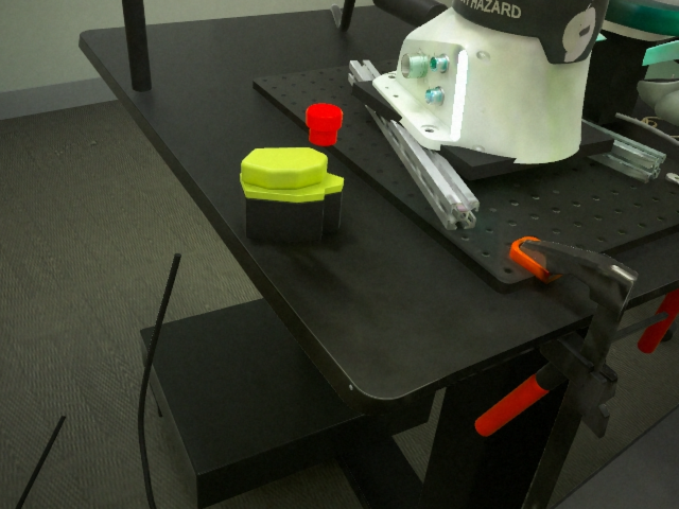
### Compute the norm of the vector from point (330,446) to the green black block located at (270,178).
Around 720 mm, point to point.

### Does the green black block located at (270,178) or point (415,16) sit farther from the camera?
Point (415,16) is the more distant one.

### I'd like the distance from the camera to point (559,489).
It's 1248 mm away.

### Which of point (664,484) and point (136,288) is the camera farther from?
point (136,288)

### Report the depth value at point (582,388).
489 mm.

